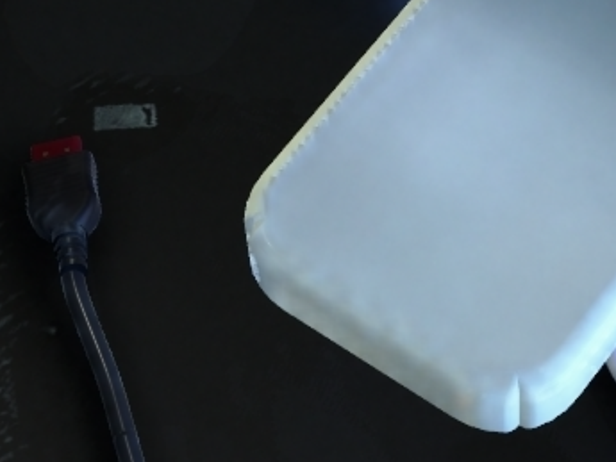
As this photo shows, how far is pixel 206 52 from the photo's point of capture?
81.3cm

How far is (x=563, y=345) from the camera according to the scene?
12.12 inches

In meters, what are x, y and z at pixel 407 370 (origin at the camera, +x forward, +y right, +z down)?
(0.312, 0.011, 0.015)

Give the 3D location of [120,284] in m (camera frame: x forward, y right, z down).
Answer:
(0.753, -0.050, 0.014)

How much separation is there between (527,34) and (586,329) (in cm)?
3.9

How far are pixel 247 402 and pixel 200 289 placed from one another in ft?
0.132

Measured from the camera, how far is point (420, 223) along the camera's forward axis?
1.038 ft

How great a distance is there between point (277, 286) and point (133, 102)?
485mm

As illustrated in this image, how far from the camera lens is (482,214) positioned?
0.316m

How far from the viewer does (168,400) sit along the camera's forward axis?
727 millimetres

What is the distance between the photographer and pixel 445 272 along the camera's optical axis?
1.027ft

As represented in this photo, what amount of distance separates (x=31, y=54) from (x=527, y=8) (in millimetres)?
493

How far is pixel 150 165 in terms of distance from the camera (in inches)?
30.82

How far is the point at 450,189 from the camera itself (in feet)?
1.044

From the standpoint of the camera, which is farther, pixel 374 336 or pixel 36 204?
pixel 36 204

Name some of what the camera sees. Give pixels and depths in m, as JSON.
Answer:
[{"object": "black cable", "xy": [61, 223], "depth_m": 0.750}]
